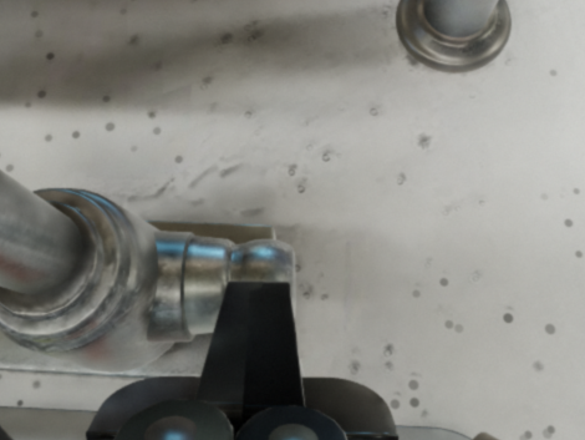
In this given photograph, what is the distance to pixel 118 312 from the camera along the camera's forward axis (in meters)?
0.121

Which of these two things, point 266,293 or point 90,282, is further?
point 90,282

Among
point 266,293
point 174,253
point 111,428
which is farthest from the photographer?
point 174,253

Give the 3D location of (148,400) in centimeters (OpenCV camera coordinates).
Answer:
(-1.7, 2.2, 6.6)

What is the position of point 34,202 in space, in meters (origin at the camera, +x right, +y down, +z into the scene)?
(-0.046, -0.003, 0.096)

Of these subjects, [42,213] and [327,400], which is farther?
[42,213]

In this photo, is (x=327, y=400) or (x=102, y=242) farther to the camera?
(x=102, y=242)

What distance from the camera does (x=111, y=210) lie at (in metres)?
0.128

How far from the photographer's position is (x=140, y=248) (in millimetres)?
126

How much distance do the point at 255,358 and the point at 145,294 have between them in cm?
6.6

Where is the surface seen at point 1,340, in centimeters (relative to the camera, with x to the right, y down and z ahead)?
(-9.2, 3.8, 17.1)

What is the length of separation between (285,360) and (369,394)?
0.037 ft

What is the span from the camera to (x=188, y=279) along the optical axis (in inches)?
5.35

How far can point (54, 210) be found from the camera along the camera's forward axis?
0.106m

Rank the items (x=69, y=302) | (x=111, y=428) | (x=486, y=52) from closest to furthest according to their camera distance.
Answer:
1. (x=111, y=428)
2. (x=69, y=302)
3. (x=486, y=52)

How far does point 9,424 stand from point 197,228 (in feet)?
0.293

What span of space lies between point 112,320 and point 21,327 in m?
0.018

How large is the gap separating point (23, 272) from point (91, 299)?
0.020 m

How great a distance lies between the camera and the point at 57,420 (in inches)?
7.05

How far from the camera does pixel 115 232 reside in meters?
0.120

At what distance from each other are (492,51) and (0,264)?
0.186 metres

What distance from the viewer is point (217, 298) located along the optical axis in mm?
137

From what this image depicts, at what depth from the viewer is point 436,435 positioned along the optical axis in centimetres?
17.5
